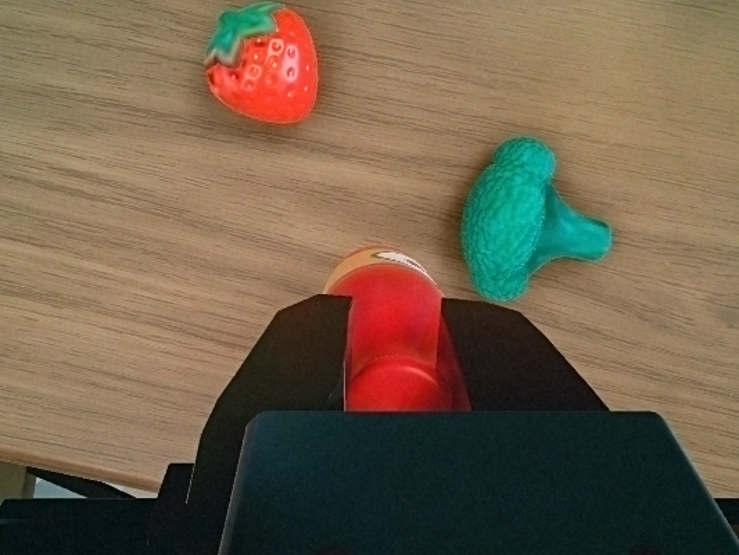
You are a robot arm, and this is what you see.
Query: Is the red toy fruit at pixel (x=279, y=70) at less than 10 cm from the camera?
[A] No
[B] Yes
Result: A
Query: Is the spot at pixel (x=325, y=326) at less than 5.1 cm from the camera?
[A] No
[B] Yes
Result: A
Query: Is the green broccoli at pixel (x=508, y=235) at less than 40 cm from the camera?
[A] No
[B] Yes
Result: B
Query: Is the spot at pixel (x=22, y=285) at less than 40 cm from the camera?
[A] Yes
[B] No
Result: A
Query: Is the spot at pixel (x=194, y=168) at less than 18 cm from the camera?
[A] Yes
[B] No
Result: B
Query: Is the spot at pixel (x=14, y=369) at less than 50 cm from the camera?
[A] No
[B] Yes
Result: B
